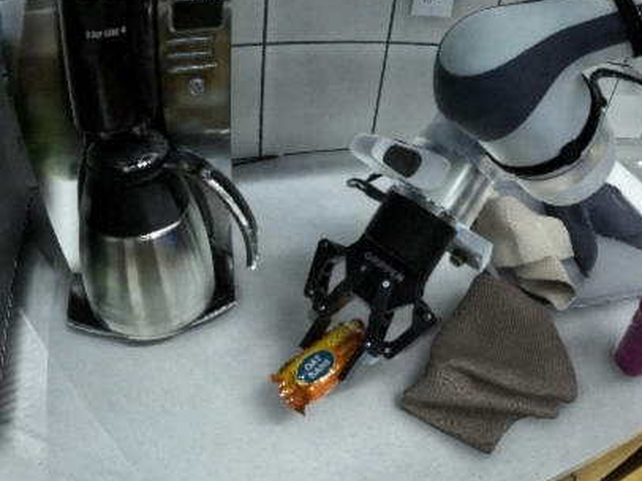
How far from the brown towel located at <509, 359> is the steel coffee carafe located at <125, 217>? Measure in m. Format: JSON
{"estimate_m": 0.432}
Kindly provide the distance between pixel <589, 255> and the snack packet located at <323, 364>. Measure in m. Format: JSON
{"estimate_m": 0.471}
Work out how far the steel coffee carafe located at <125, 217> is from the camera's viewpoint. Measure in m. Format: JSON
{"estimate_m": 0.429}
Give me the range from the camera to the snack packet located at <323, 364>. Measure in m. Format: JSON
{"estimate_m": 0.450}
the depth at the brown towel located at <509, 359>? Measure in m. Format: JSON
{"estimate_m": 0.520}
Could you check which is nearer to the camera, pixel <589, 255> or pixel <633, 397>? Format: JSON
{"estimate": "pixel <633, 397>"}
the camera and pixel <97, 348> more than 0.87 m apart? Format: JSON
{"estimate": false}
